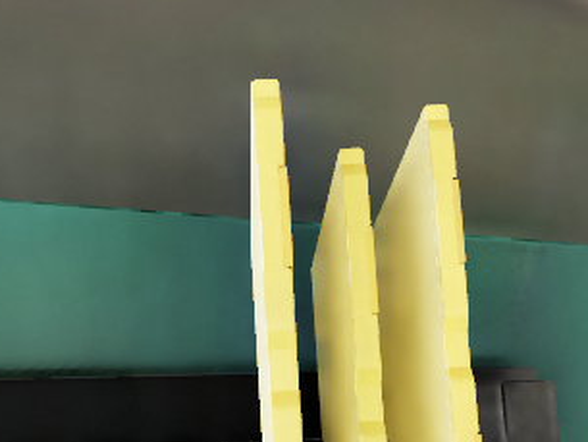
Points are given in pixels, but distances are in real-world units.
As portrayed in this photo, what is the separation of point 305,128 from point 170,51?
0.145 ft

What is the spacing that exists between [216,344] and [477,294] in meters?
0.080

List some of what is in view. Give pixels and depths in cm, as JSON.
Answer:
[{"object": "racked board", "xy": [265, 213], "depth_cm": 16.9}]

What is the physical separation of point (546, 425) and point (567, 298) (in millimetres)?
53

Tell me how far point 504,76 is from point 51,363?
16.4 cm

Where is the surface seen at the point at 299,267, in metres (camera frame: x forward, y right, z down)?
(0.330, 0.002, 0.013)

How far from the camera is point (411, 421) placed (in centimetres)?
24.5

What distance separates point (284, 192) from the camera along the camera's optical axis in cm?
17.0

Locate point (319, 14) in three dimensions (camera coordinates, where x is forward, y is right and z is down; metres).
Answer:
(0.352, 0.007, -0.061)

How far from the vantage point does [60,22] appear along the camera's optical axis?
1.070 ft

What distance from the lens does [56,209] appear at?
312mm

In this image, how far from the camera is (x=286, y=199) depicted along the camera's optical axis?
170mm

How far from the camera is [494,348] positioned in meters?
0.343

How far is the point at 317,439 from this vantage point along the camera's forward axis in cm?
28.3

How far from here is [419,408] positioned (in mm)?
233
